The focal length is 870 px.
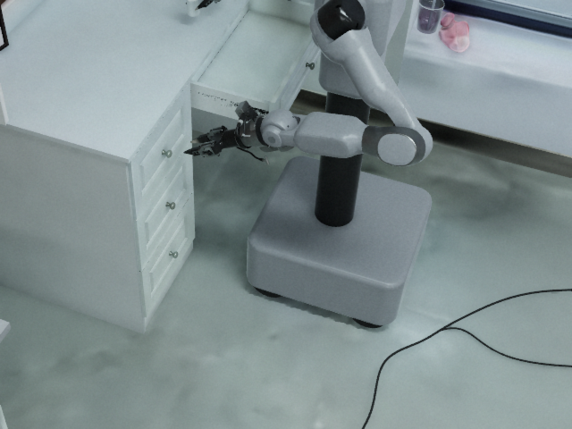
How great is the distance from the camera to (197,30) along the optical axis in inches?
104.33

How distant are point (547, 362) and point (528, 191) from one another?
0.80m

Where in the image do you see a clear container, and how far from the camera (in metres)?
(429, 19), 3.288 metres

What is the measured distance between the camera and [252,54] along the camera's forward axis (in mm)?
2793

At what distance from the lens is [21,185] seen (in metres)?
2.47

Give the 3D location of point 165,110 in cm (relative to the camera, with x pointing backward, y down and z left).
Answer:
(-238.2, -28.6, 33.0)

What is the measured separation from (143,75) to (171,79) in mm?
82

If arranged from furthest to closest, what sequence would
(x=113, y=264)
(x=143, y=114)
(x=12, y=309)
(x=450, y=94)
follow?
1. (x=450, y=94)
2. (x=12, y=309)
3. (x=113, y=264)
4. (x=143, y=114)

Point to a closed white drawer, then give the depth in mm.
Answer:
(162, 266), 2738 mm

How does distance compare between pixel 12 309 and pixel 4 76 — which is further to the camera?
pixel 12 309

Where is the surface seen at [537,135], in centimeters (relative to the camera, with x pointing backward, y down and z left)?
(-334.7, -30.5, -97.1)

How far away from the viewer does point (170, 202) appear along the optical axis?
8.664 feet

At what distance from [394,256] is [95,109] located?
102.2cm

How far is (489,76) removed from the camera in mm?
3238

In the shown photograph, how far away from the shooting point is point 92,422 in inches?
100.36

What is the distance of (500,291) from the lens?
298.8cm

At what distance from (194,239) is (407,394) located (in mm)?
933

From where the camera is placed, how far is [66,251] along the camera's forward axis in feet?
8.58

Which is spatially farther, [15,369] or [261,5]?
[261,5]
